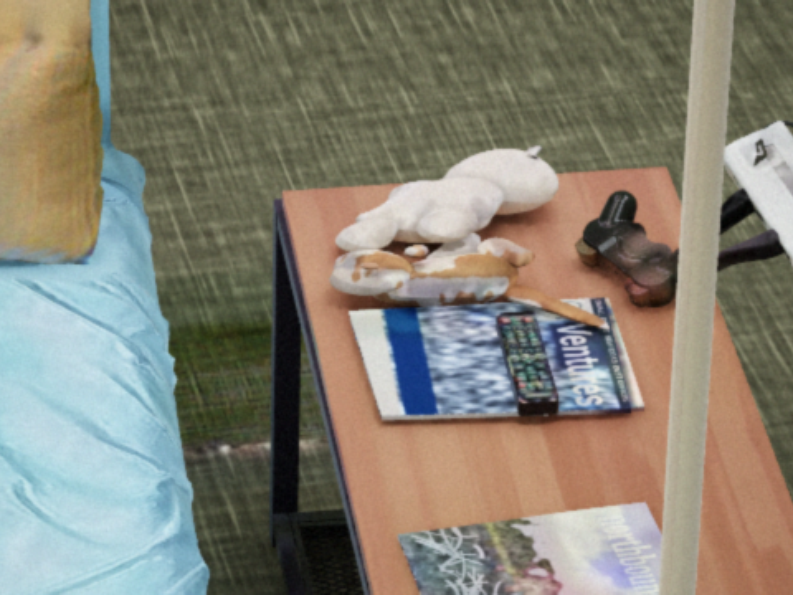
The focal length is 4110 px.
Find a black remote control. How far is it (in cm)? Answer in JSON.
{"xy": [524, 382], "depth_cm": 427.4}
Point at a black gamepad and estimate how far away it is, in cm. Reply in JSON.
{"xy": [613, 225], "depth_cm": 449.9}
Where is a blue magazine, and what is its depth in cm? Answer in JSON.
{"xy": [470, 379], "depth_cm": 431.0}
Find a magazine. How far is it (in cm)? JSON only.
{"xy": [635, 397], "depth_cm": 429.9}
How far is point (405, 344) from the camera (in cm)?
436.0
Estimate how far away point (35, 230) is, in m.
4.531
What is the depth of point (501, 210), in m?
4.565
